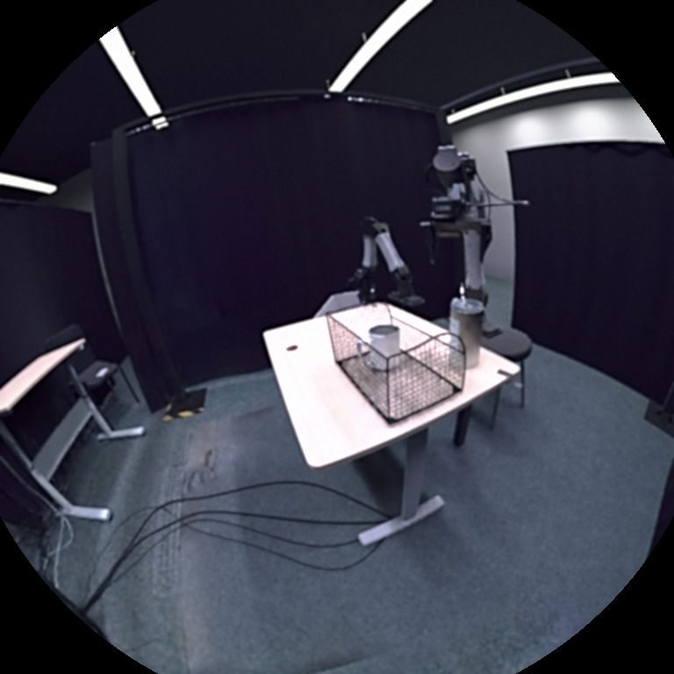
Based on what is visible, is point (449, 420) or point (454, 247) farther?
point (454, 247)

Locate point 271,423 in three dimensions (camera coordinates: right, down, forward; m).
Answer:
(-0.390, 0.515, 1.477)

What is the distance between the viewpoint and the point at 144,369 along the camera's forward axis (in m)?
1.61

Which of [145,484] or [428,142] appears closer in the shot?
[145,484]

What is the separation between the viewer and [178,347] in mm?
1855

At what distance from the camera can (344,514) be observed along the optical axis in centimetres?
88.0

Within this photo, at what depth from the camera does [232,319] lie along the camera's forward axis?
1906 millimetres

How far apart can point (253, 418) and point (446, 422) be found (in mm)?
1142

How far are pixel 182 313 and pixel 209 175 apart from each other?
106.9 cm

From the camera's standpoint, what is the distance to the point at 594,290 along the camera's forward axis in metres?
1.19

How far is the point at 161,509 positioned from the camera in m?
0.88

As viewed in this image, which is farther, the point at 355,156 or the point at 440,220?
the point at 355,156

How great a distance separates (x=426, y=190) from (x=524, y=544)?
260.3cm

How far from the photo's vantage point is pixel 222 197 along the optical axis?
61.97 inches

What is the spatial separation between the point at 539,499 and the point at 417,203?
232.4cm

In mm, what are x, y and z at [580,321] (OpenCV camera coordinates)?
(1792, -113, 1345)

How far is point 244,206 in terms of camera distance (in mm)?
1655
